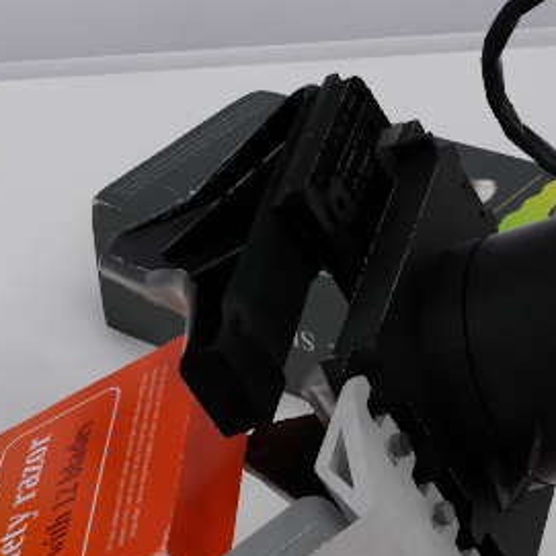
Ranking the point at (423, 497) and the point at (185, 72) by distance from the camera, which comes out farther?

The point at (185, 72).

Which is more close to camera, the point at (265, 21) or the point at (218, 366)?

The point at (218, 366).

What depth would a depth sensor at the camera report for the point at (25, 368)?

About 0.795 meters.

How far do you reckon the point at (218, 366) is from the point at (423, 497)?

About 0.053 meters.

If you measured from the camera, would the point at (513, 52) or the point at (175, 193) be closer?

The point at (175, 193).

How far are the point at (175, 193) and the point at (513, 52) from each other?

About 0.253 meters.

